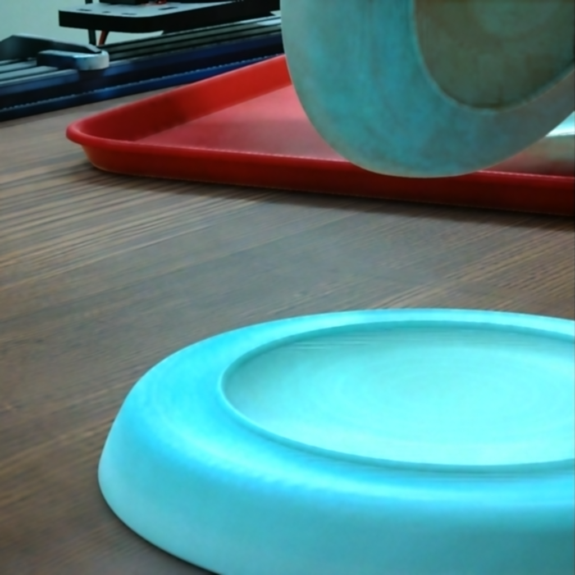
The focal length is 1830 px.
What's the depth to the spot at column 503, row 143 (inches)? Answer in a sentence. That's 23.7 inches.
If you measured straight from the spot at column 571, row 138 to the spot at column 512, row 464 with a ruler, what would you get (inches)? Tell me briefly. Approximately 14.5 inches.
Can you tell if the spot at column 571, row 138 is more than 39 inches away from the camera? No
